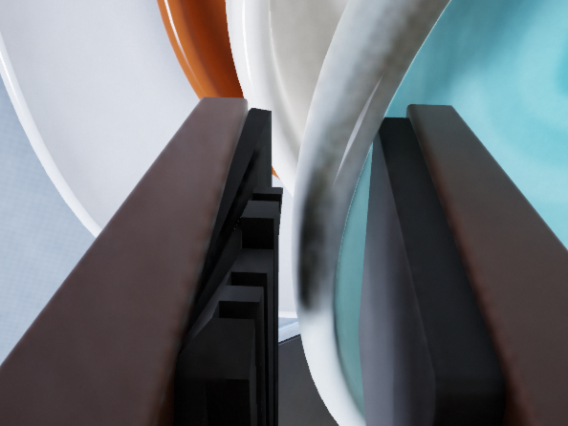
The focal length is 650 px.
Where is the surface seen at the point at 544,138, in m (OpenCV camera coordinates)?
(0.042, -0.012, 0.103)

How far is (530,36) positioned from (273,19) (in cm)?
5.0

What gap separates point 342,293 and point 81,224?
0.471 ft

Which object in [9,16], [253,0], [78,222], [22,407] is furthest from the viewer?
[78,222]

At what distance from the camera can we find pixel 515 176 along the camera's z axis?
0.345 ft

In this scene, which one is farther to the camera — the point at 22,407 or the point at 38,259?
the point at 38,259

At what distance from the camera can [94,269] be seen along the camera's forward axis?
0.113 ft

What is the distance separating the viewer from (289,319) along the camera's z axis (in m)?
0.247

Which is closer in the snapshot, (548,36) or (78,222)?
(548,36)

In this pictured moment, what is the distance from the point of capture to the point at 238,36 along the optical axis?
0.307 feet

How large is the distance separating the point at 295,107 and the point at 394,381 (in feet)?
0.291

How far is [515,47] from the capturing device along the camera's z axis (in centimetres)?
9.1

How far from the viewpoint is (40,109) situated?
135 millimetres

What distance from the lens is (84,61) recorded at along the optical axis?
0.139 meters

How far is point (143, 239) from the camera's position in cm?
3.7

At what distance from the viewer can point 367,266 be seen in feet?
0.203

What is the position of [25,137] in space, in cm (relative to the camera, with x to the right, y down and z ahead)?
(-7.0, -2.1, 18.1)

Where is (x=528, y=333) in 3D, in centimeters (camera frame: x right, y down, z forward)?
(1.1, 0.6, 3.0)

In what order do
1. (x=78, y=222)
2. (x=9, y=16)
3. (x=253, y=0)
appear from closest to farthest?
(x=253, y=0) < (x=9, y=16) < (x=78, y=222)

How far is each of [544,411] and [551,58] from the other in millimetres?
81
